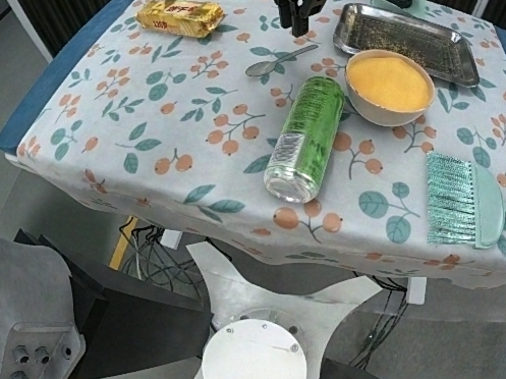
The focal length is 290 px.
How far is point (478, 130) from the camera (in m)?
0.362
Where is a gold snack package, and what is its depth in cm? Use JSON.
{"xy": [173, 15], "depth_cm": 42.0}
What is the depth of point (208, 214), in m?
0.329
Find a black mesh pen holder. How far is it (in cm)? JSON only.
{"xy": [403, 4], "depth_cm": 51.4}
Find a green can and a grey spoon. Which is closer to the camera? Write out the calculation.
Green can: at (303, 127), depth ~ 28.7 cm
Grey spoon: at (267, 67), depth ~ 40.9 cm
Comparison: 28.7 < 40.9
Closer: green can
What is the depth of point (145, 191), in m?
0.332
